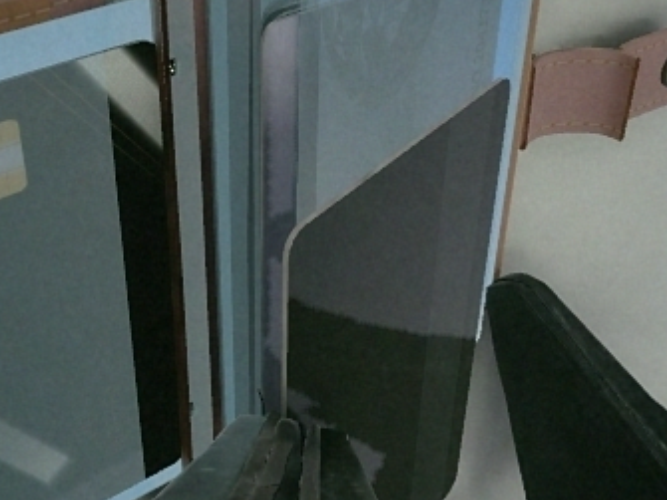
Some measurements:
From the lens, the black card @ (393, 287) is about 0.155 m away.
The actual distance between the black card @ (393, 287) and the spot at pixel (315, 447) is close to 0.030 m.
When the spot at pixel (628, 84) and the spot at pixel (359, 261) are compared by distance to the camera, the closer is the spot at pixel (359, 261).
Looking through the camera, the spot at pixel (373, 198) is about 0.140 m away.
